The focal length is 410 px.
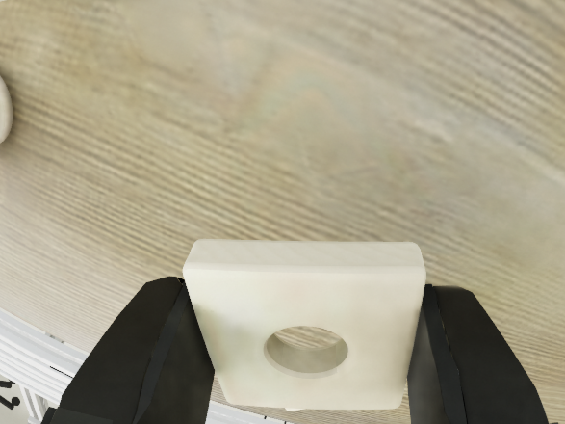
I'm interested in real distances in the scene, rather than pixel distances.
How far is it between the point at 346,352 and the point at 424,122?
0.092m

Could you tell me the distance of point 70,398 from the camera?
0.055 metres

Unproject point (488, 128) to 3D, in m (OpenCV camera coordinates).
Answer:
(0.076, -0.031, 0.136)

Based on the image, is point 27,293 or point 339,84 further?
point 27,293

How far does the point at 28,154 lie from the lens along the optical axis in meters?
0.169

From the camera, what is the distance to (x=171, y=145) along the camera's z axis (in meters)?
0.157

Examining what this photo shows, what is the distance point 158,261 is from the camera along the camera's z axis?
7.56 inches

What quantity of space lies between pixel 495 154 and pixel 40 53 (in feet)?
0.613

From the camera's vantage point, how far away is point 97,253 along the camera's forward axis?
19.5cm

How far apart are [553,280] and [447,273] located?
0.197ft

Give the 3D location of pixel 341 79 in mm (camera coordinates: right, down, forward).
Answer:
(19, -45, 135)

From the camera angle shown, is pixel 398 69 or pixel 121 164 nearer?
pixel 398 69

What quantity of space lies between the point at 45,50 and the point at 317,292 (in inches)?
5.83

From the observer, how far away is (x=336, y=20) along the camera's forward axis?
124 millimetres

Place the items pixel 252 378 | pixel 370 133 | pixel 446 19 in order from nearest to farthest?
pixel 252 378, pixel 446 19, pixel 370 133

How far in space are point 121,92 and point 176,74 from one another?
2.5 cm

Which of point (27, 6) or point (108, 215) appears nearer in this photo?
point (27, 6)

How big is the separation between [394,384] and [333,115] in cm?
9.4

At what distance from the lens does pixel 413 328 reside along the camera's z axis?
72 mm

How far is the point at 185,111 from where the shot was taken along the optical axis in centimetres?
14.9

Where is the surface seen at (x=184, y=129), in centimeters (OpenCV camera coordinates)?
(-3.8, -3.1, 15.3)

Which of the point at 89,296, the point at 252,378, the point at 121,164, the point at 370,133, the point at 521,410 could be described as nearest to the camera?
the point at 521,410

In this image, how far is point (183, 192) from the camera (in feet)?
0.552
